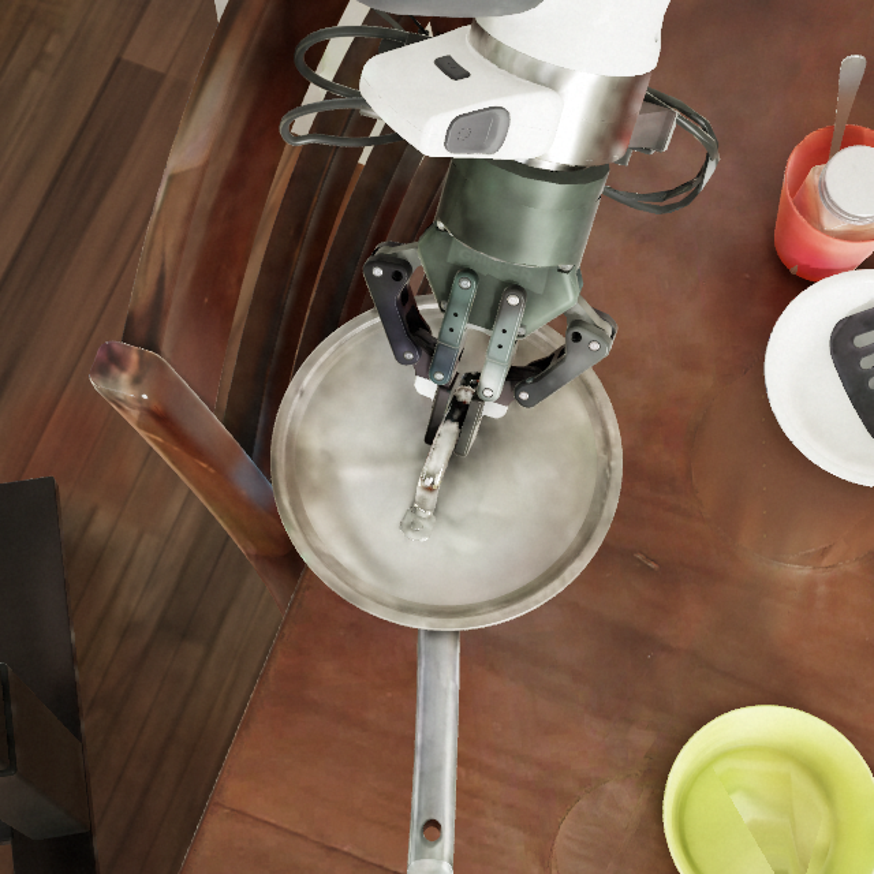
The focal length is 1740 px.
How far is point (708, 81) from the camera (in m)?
1.129
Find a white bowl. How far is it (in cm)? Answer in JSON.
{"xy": [821, 393], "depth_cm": 106.1}
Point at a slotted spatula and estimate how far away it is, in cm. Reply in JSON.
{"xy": [851, 366], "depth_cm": 106.0}
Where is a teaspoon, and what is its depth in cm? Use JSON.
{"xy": [848, 82], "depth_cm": 99.0}
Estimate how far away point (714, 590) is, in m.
1.024
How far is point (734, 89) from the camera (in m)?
1.127
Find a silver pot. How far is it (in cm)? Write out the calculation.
Location: (434, 723)
Edge pixels: (413, 751), (457, 752)
Size in pixels = √((457 - 413)² + (752 - 751)²) = 44 px
Real size ≈ 2.2 cm
Depth = focal length · real size / size in pixels = 1740 · 2.2 / 44 = 87.0 cm
